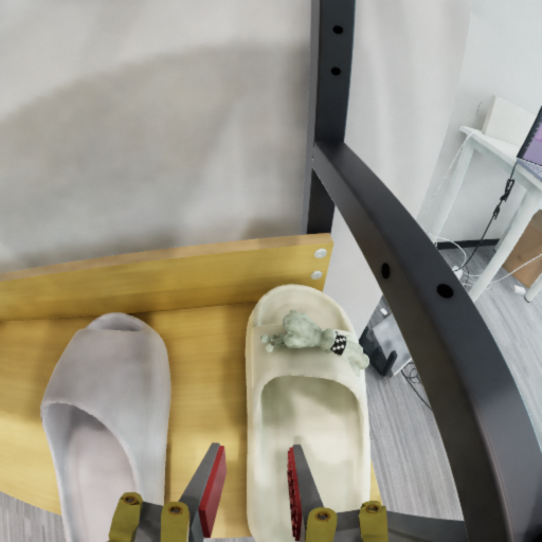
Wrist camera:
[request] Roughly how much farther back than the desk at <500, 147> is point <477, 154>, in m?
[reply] approximately 0.263 m
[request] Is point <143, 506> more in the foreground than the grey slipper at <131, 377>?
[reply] yes
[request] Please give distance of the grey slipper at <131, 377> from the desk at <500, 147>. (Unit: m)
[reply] approximately 1.219 m
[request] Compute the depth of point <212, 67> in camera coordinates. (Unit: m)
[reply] approximately 0.170 m
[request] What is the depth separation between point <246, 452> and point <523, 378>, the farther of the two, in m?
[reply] approximately 0.627 m
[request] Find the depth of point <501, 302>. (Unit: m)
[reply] approximately 1.125 m
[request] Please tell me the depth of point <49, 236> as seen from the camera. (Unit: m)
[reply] approximately 0.252 m
